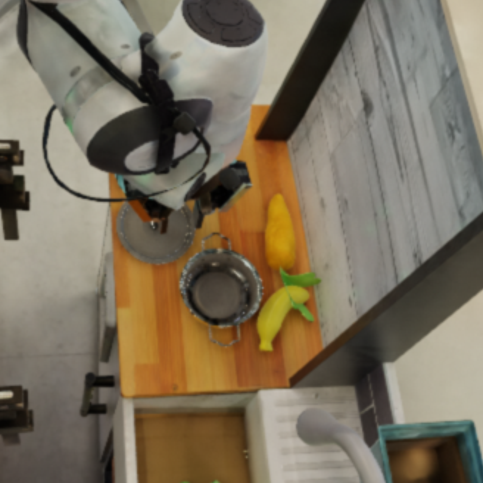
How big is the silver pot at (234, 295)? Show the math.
True span ~ 9.9 cm
Edge pixels: (184, 268), (256, 311)
Apparent span = sqrt((256 - 184)**2 + (311 - 268)**2) = 84 px
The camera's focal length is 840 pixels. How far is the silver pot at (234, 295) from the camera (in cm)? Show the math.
Depth = focal length * true span / apparent span = 840 * 9.9 / 84 = 99.0 cm
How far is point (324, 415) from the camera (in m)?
0.81
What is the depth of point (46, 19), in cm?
68.7
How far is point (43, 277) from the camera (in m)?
1.61
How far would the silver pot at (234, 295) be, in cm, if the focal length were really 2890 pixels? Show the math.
Depth = focal length * true span / apparent span = 2890 * 9.9 / 84 = 340.6 cm
